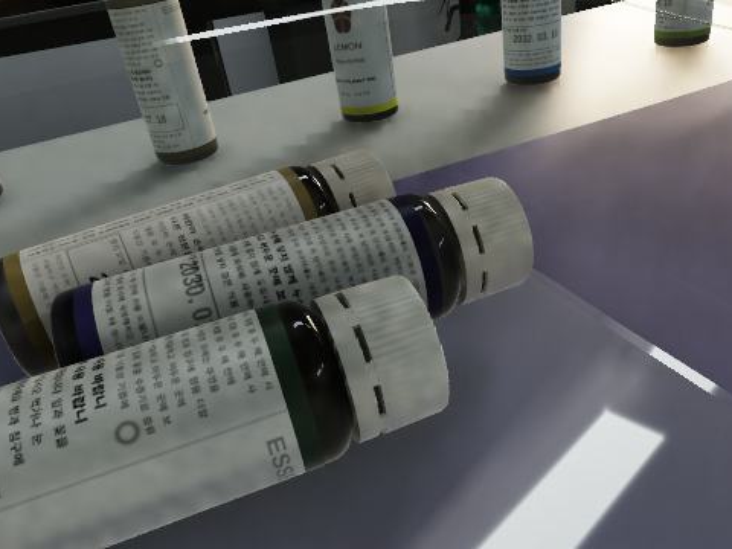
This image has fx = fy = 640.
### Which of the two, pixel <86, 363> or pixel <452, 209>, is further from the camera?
pixel <452, 209>

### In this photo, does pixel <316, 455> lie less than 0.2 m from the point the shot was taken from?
yes

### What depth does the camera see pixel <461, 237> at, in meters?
0.107 m

